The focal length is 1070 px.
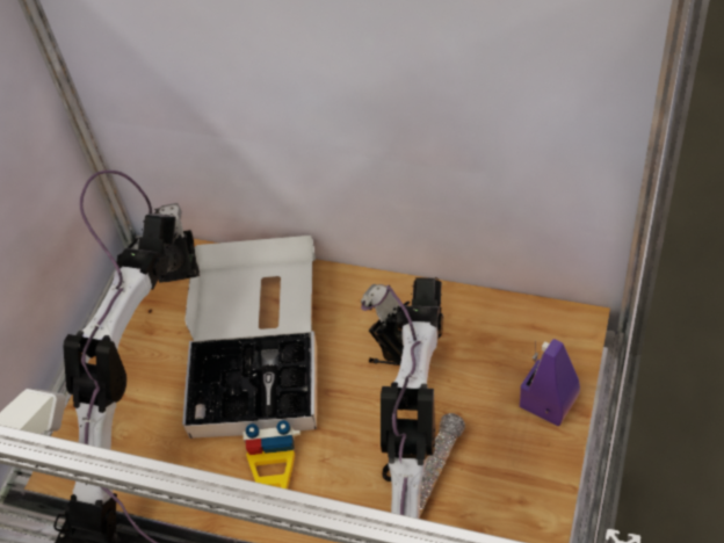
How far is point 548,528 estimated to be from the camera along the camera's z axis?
205.8 centimetres

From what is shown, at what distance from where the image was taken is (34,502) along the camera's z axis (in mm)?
2209

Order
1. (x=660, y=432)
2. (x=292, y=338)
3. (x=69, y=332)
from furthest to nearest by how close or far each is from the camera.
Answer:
1. (x=660, y=432)
2. (x=69, y=332)
3. (x=292, y=338)

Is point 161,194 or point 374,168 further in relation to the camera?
point 161,194

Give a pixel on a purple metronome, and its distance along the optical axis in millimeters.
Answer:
[552, 381], 2103 millimeters

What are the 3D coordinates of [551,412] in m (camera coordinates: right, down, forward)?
(0.386, 0.287, 2.175)

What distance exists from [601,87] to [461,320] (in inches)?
27.17

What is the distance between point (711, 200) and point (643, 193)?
5.258ft

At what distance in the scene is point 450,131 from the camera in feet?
6.776

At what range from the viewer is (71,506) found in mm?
2004

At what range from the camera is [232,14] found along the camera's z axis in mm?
1984

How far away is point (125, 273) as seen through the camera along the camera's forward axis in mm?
2039

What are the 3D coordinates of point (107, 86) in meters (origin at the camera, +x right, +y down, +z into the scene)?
(-0.534, -0.388, 2.244)

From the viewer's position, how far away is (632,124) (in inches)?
75.68

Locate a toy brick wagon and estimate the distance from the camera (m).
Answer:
(280, 442), 2.180 m

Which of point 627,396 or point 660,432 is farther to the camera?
point 660,432

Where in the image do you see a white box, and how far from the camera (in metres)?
[267, 291], 2.412 metres

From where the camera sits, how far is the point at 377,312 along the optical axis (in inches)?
85.19

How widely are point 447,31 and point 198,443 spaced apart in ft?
3.274

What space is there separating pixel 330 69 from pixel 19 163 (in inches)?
26.40
